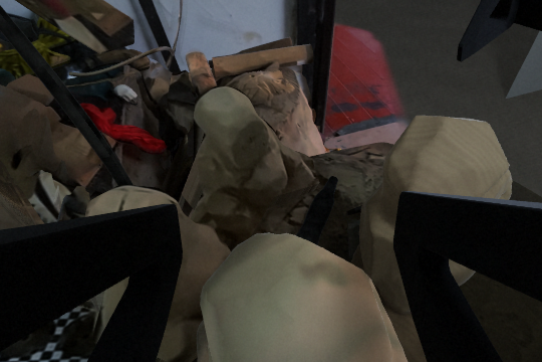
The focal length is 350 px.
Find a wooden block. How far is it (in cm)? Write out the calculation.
Location: (298, 57)
Edges: (213, 67), (313, 53)
Apparent size = √((313 − 213)² + (67 − 53)²) = 101 px
Real size ≈ 22.2 cm
Distance from the camera = focal length × real size ÷ apparent size = 350 × 22.2 ÷ 101 = 76.9 cm
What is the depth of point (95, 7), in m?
0.252
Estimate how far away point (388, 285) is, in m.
0.237
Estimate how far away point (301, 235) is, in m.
0.329
